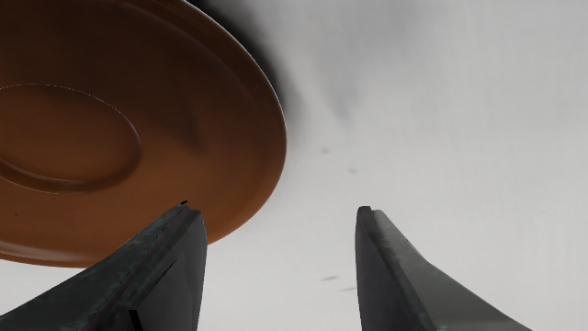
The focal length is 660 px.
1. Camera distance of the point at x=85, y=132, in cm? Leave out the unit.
16.3
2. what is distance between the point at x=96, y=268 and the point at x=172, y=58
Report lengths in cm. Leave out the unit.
5.5
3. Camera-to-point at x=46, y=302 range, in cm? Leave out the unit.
8.9
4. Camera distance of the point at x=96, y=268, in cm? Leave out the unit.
10.1
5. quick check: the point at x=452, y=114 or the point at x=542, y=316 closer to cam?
point at x=452, y=114
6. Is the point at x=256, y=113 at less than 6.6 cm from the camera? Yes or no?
no
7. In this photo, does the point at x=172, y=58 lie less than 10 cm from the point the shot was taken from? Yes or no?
no
